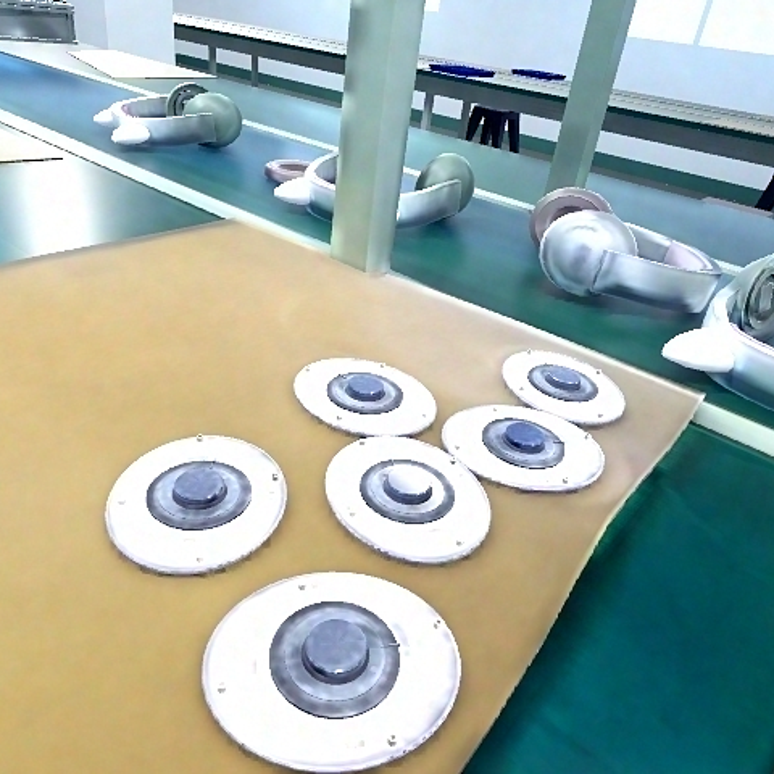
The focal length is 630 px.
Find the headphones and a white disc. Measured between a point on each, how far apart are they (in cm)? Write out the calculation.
Headphones: at (755, 289), depth ≈ 57.5 cm
White disc: at (331, 642), depth ≈ 24.0 cm
Gap in the image plane ≈ 40.6 cm
Depth gap = 57.5 - 24.0 = 33.5 cm
Straight-line distance = √(gap in the image plane² + depth gap²) = √(40.6² + 33.5²) = 52.6 cm
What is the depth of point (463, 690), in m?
0.242
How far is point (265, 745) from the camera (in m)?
0.212
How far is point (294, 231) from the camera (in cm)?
70.8
